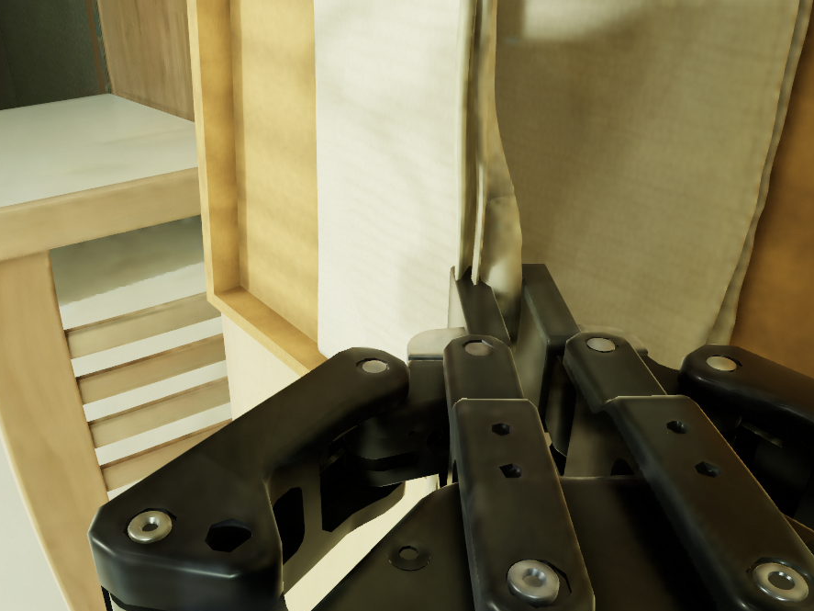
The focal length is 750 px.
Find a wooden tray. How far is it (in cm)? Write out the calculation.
Position in the image: (218, 152)
Endpoints: (197, 148), (234, 147)
Size in pixels = √((234 - 197)² + (148 - 147)²) = 37 px
True size ≈ 1.8 cm
Depth = focal length · true size / size in pixels = 750 · 1.8 / 37 = 36.5 cm
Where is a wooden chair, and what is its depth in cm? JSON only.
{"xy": [9, 301], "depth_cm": 56.4}
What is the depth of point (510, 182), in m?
0.16
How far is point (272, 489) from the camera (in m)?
0.10
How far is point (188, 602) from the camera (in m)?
0.09
